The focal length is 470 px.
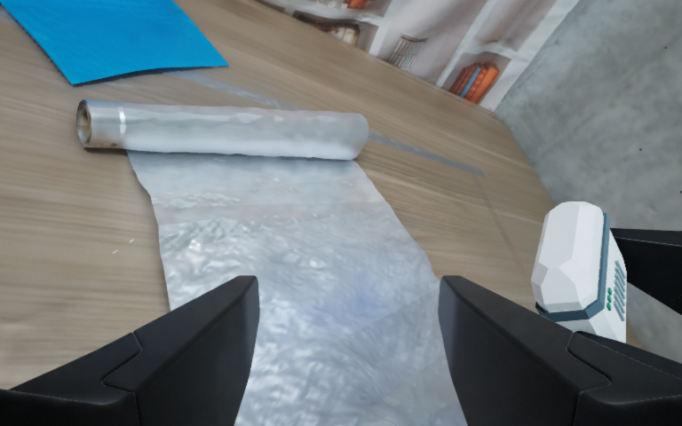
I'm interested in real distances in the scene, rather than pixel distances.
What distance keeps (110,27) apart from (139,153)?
18.5 centimetres

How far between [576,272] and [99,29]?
533mm

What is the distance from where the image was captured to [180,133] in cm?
44.4

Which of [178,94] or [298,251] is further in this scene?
[178,94]

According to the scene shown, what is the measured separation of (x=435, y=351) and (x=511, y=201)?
47.5 cm

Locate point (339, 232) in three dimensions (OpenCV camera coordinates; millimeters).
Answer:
(-1, 20, 492)

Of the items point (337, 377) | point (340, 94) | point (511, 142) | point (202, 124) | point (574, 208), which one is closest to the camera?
point (574, 208)

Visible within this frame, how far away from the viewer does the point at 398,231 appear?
54.4cm

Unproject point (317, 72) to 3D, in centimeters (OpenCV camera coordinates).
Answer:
(-3.7, -22.2, 74.4)

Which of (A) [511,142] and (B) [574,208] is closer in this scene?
(B) [574,208]

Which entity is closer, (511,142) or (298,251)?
(298,251)

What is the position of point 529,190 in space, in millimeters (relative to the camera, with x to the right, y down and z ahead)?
(380, -46, 949)

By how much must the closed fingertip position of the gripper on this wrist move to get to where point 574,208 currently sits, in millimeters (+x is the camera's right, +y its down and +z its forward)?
(93, -21, 87)

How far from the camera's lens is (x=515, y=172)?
0.965 metres

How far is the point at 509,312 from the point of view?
0.257ft

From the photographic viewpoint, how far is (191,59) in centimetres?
56.9

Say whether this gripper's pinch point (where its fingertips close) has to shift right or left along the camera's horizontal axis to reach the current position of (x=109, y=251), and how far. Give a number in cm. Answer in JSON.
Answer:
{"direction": "left", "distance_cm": 18.2}

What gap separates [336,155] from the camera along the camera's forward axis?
1.972 ft

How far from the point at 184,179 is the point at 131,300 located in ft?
0.409

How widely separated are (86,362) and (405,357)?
420mm

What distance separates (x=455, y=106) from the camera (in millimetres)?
1000

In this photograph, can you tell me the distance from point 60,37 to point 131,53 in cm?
6.7

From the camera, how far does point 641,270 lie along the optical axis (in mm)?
213

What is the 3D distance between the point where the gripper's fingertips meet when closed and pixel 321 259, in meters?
0.348

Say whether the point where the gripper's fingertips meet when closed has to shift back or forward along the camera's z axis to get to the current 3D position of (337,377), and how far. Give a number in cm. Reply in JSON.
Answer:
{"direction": "forward", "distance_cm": 28.6}

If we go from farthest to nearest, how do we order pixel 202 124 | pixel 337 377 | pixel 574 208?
1. pixel 202 124
2. pixel 337 377
3. pixel 574 208

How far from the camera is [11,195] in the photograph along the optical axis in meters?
0.350
